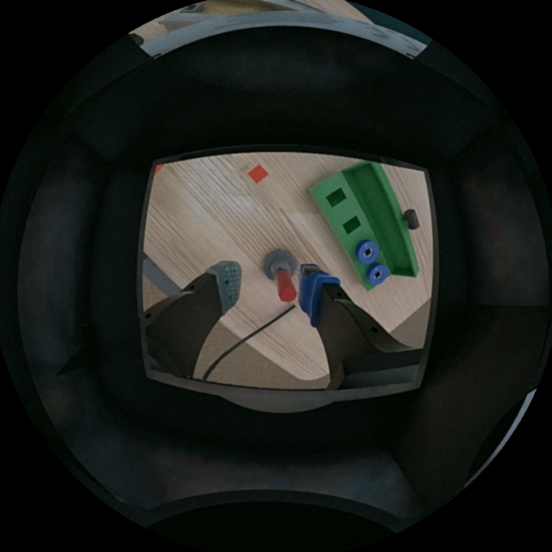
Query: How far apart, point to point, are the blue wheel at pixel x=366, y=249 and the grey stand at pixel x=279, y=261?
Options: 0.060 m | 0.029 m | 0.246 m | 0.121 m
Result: 0.121 m
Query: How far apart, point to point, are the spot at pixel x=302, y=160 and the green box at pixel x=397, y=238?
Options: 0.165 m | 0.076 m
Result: 0.165 m
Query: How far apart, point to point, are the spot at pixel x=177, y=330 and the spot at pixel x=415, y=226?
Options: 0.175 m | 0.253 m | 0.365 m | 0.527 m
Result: 0.253 m
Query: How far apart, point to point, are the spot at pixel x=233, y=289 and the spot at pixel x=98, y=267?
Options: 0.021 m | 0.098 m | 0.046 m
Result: 0.098 m
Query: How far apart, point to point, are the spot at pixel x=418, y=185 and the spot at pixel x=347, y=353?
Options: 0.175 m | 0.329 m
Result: 0.329 m
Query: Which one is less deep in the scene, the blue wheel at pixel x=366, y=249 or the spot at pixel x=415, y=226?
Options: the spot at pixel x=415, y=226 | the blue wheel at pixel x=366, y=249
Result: the spot at pixel x=415, y=226
